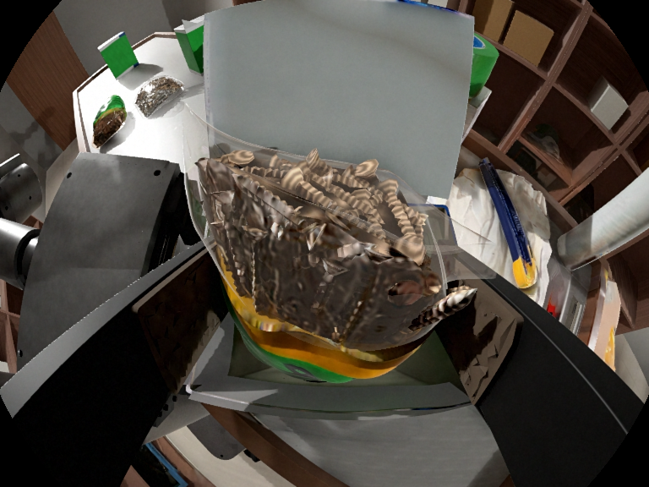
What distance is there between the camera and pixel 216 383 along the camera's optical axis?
0.073 m

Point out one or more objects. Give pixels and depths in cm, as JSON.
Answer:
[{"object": "green carton", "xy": [124, 59], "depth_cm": 41.4}]

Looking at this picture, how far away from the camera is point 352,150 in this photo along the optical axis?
7.8 cm

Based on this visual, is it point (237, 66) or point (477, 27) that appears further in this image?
point (477, 27)

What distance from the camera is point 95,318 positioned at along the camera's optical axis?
0.029 metres

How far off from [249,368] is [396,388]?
8.8 centimetres

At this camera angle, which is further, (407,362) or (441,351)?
(407,362)

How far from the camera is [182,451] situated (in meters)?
0.839

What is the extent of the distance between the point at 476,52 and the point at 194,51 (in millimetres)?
450

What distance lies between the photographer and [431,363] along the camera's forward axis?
3.92 inches

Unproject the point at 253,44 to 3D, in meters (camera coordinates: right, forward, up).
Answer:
(-0.024, 0.062, 0.067)

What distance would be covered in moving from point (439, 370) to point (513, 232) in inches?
7.64

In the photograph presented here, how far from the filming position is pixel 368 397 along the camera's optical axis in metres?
0.071

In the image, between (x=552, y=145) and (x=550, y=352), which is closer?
(x=550, y=352)

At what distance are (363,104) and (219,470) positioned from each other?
1.543m

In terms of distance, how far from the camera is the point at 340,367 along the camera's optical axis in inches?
2.17

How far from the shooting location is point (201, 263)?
0.198 ft

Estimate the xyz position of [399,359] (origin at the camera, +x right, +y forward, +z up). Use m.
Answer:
(0.018, 0.052, -0.028)
